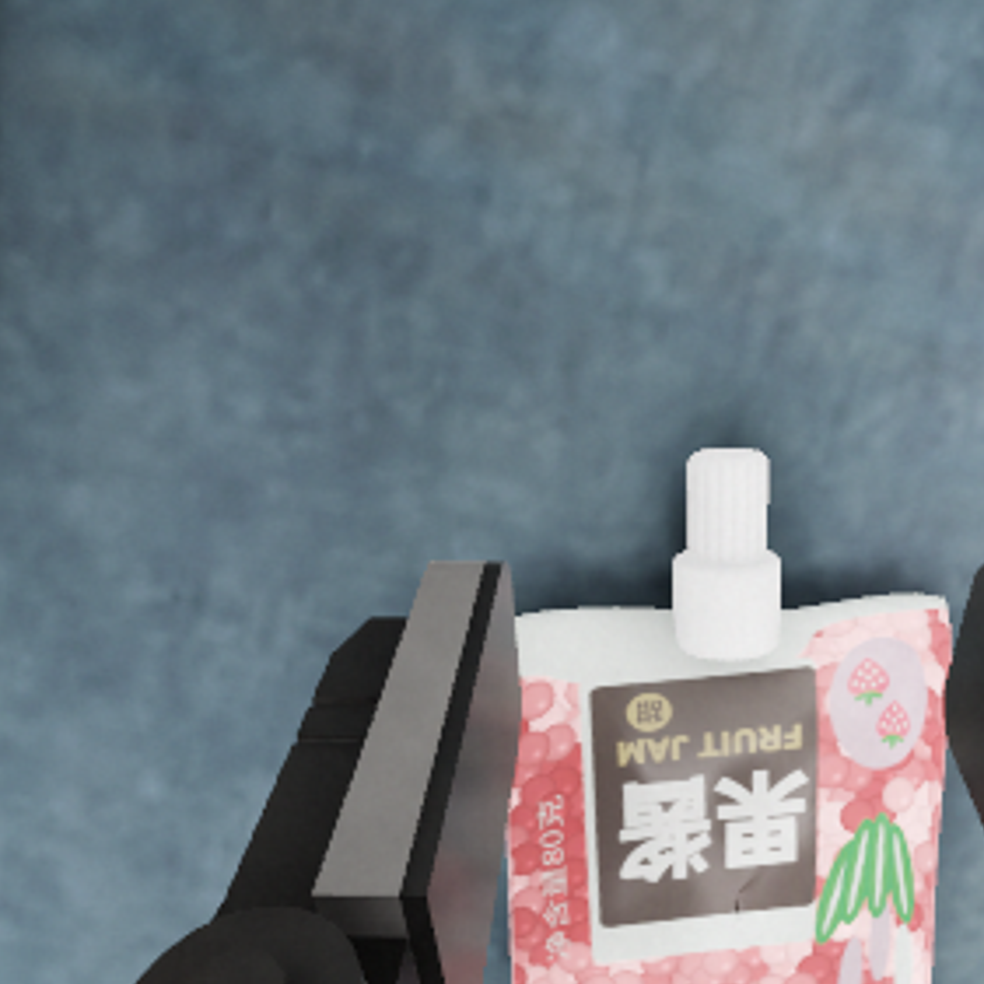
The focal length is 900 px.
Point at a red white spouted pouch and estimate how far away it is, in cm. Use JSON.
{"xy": [726, 719], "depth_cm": 15.9}
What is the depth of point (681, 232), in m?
0.153
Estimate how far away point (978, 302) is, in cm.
15.6
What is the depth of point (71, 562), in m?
0.169
